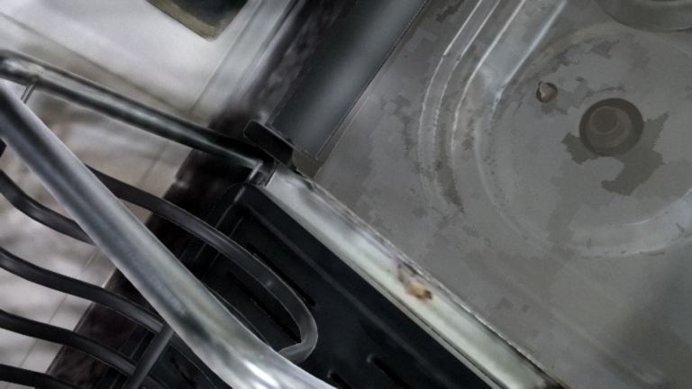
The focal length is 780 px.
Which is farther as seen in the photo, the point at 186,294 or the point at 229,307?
the point at 229,307

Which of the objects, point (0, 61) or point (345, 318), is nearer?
point (0, 61)

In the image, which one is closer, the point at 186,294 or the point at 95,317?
the point at 186,294

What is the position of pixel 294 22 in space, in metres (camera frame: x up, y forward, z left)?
(0.118, 0.535, 0.036)

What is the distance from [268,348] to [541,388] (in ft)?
0.825

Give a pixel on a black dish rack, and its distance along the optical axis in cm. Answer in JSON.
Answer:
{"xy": [172, 326], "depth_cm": 23.4}

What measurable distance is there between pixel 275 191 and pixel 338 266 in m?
0.094

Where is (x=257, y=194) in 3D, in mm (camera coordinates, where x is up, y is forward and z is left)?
(0, 530, 60)

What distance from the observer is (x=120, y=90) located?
1.534 feet

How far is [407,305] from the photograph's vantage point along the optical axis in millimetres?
483

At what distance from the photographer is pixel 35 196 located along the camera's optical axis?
46.4 centimetres

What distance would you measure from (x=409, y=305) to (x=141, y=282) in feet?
0.869

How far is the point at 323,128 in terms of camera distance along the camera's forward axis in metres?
0.467

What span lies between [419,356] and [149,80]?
0.763ft

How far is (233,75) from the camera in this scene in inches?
20.71

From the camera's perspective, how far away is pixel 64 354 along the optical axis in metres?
0.544

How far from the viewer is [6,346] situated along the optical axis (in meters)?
0.508

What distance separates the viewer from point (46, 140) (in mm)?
284
